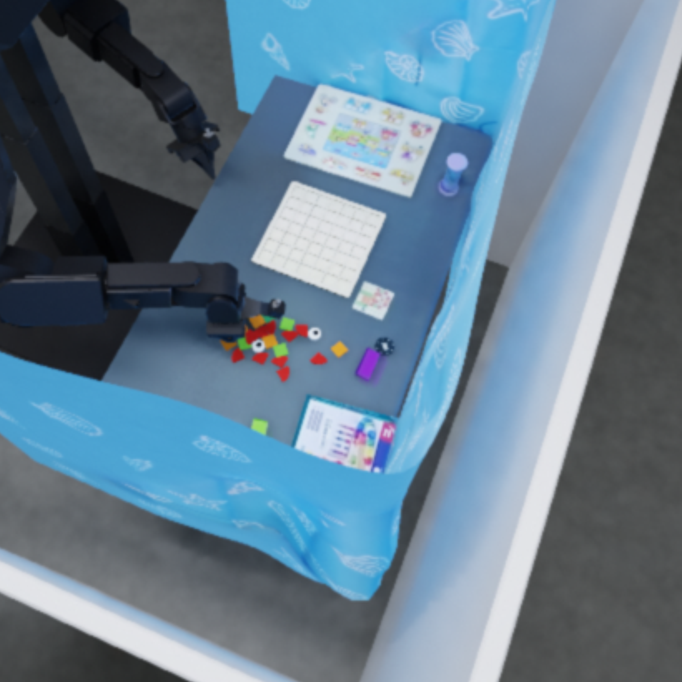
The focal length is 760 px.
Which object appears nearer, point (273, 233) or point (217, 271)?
point (217, 271)

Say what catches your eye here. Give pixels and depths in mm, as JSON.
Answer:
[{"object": "white grid board", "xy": [316, 242], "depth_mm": 1591}, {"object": "puzzle board", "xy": [371, 145], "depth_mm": 1698}]

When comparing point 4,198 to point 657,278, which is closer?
point 4,198

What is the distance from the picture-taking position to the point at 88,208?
1.806m

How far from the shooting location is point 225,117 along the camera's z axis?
2648mm

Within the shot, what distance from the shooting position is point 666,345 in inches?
92.98

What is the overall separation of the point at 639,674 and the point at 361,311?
1.256m

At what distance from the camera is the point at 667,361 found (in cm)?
233.9

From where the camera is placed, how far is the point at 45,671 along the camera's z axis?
190.2cm

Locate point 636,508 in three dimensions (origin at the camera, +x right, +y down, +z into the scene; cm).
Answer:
(82.9, 47.1, 214.9)

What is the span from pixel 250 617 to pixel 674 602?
1137mm

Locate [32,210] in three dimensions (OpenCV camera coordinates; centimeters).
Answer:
(-101.8, -43.1, 246.0)

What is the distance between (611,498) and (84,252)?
1575 millimetres

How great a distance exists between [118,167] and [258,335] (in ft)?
4.366

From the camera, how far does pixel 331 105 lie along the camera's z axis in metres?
1.739

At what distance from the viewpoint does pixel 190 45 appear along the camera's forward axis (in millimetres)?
2774

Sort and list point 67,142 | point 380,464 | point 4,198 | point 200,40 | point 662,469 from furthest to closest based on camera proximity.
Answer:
point 200,40 > point 662,469 > point 67,142 > point 380,464 > point 4,198

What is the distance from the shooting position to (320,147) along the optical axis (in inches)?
66.54
